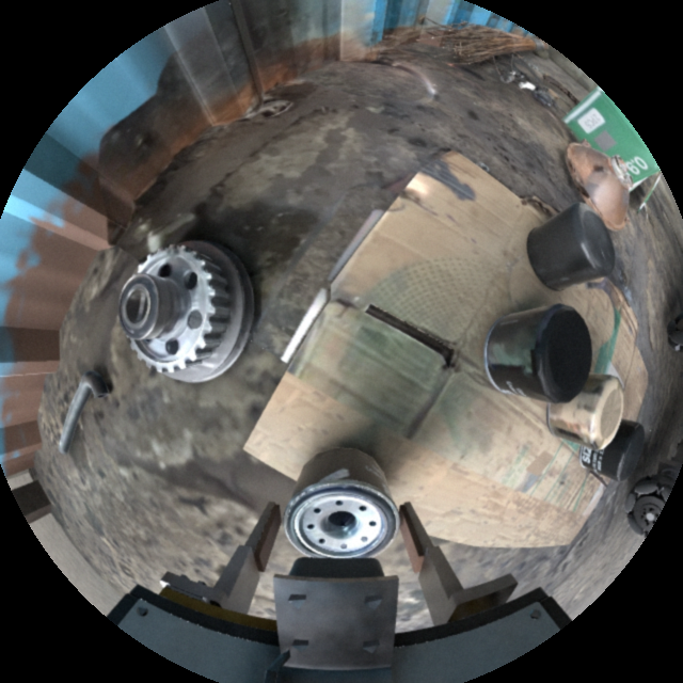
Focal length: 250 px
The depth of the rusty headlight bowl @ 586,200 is 0.170 meters.
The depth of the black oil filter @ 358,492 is 0.114 meters.
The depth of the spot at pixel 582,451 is 0.165 meters.
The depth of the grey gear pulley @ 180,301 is 0.134 meters.
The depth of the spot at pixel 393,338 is 0.175 meters.
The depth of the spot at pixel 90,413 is 0.177 meters.
